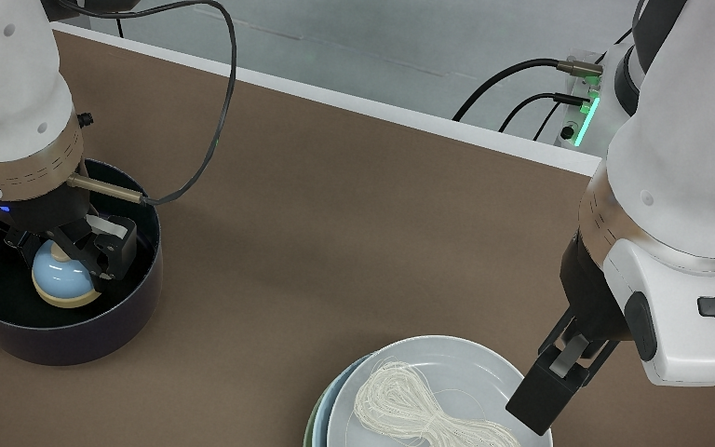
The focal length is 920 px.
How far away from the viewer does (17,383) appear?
2.558 feet

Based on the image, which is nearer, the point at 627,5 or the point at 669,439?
the point at 669,439

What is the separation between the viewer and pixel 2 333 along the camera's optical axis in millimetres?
743

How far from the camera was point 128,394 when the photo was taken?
785mm

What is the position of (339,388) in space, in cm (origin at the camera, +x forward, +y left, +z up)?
(75.7, 1.5, -13.6)

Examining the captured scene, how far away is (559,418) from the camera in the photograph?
32.15 inches

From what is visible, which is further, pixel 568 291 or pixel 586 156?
pixel 586 156

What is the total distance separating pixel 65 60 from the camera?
98.2cm

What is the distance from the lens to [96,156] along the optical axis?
0.917m

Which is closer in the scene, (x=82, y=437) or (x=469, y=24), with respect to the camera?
(x=82, y=437)

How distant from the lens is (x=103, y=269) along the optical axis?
758 mm

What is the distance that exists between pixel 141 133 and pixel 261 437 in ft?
1.133

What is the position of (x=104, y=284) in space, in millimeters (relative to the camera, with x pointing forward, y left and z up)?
(791, 217, -52)

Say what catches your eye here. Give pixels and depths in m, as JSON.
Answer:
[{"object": "white vermicelli", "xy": [379, 408], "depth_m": 0.723}]

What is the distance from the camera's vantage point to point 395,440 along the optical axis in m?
0.744

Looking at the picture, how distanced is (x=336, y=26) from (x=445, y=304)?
1.061m

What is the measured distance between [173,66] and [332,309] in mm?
336

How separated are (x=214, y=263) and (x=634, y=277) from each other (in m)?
0.507
